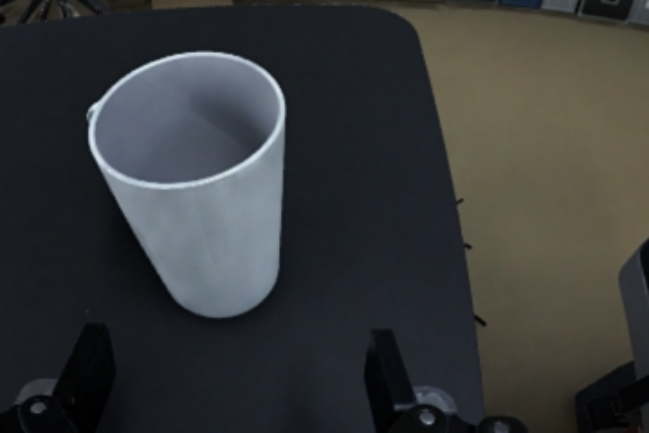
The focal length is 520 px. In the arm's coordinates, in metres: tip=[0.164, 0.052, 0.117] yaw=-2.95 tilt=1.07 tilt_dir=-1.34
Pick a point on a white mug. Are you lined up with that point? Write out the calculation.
White mug: pixel (168, 143)
Spot straight below the gripper: (259, 405)
Offset right in the image ≈ -0.044 m
Offset up in the image ≈ 0.116 m
Image right, in the arm's axes = (cos(yaw), sin(yaw)) = (cos(-2.95), sin(-2.95)) = (-0.982, -0.190)
Image up, in the arm's axes = (-sin(yaw), cos(yaw)) = (0.190, -0.982)
Move = offset right × image right + offset up × image up = -0.044 × (-0.982, -0.190) + 0.116 × (0.190, -0.982) = (0.065, -0.106) m
Goal = tip + move = (0.164, 0.052) + (0.065, -0.106) = (0.229, -0.054) m
Distance to move = √(0.065² + (-0.106)²) = 0.124 m
Lined up (within 0.02 m)? 0.124 ≥ 0.02, so no
